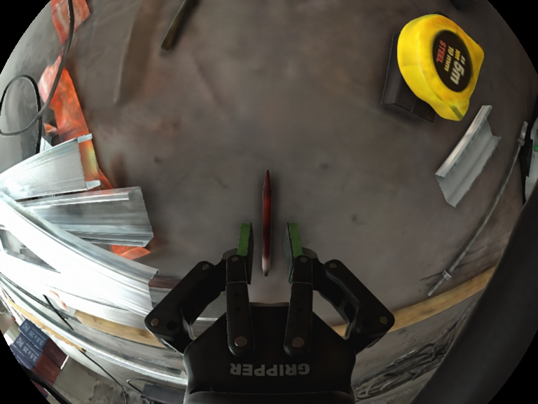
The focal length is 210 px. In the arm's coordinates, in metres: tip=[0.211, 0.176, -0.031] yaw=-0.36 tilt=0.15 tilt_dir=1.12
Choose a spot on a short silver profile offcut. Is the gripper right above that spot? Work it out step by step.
Short silver profile offcut: pixel (454, 178)
Going straight down, the gripper lands at: (269, 231)
Gap right in the image: about 0.208 m
Gap up in the image: about 0.052 m
Image right, in the arm's axes = (cos(yaw), sin(yaw)) = (cos(-0.36), sin(-0.36)) = (0.936, -0.352)
Image up, in the arm's axes = (-sin(yaw), cos(yaw)) = (0.352, 0.936)
Move = gap right * image right + gap up * image up = 0.208 * (0.936, -0.352) + 0.052 * (0.352, 0.936) = (0.213, -0.025) m
New position = tip + move = (0.211, 0.176) + (0.213, -0.025) = (0.424, 0.151) m
Distance to move = sqrt(0.213^2 + (-0.025)^2) = 0.214 m
Lined up (within 0.02 m)? 0.214 >= 0.02, so no
